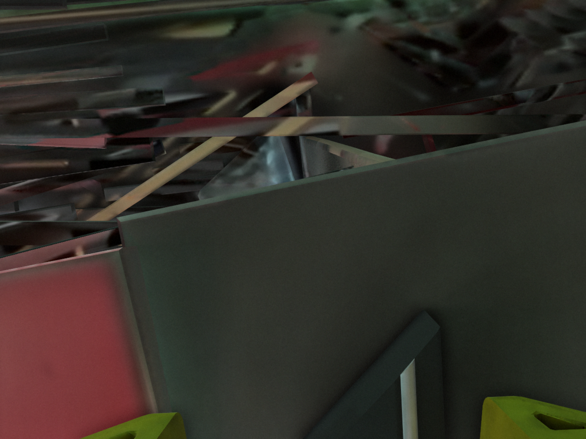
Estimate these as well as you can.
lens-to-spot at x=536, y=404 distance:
8.3 centimetres
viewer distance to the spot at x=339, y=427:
9.9 centimetres
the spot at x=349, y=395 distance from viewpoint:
10.7 centimetres
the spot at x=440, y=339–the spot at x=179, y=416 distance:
4.4 centimetres
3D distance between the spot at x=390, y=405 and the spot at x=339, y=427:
1.1 centimetres
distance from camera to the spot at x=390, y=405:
9.4 centimetres
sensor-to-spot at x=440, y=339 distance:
9.5 centimetres
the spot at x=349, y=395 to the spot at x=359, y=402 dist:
0.7 centimetres
